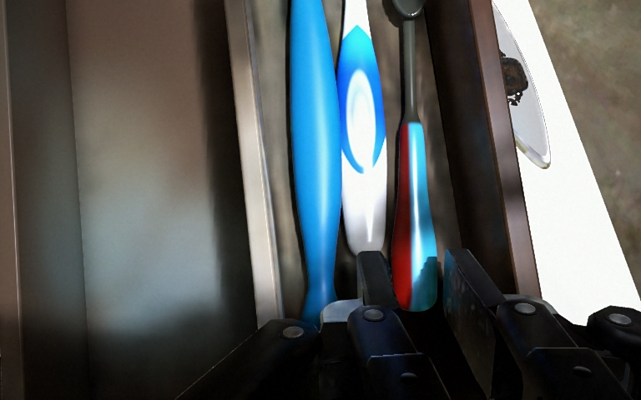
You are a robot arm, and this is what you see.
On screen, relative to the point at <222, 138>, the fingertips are lower.
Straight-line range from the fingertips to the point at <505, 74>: 13.7 cm.
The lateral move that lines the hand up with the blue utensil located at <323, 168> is 2.6 cm left.
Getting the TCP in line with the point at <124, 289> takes 9.4 cm left and 1.2 cm down.
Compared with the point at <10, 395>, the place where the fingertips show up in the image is higher.
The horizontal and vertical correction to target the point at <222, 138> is 6.1 cm left and 3.6 cm up.
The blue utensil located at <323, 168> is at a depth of 17.5 cm.
